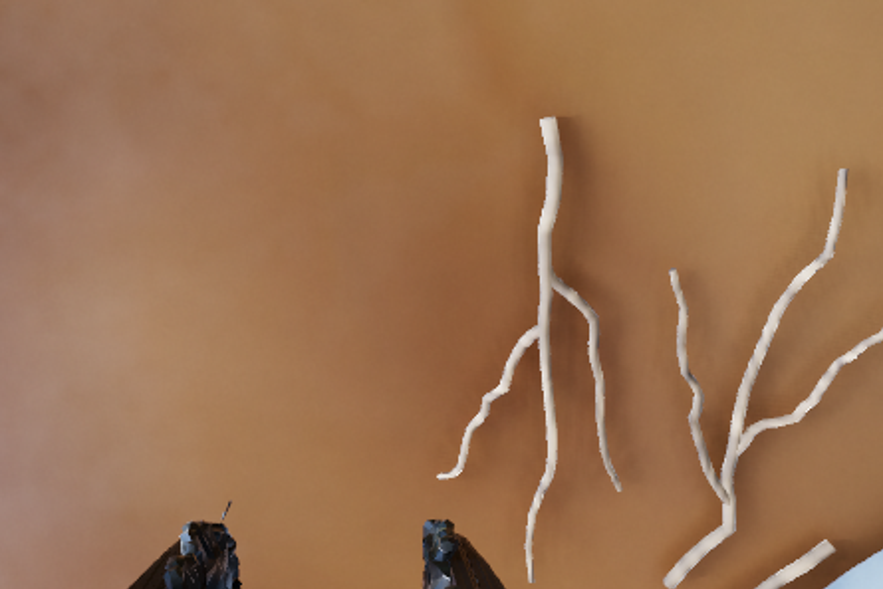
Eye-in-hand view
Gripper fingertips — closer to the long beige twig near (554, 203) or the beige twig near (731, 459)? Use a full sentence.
Of the long beige twig near (554, 203) and the beige twig near (731, 459), the one the claw is nearest to is the long beige twig.
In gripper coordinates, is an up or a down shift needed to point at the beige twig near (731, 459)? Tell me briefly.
It's down.
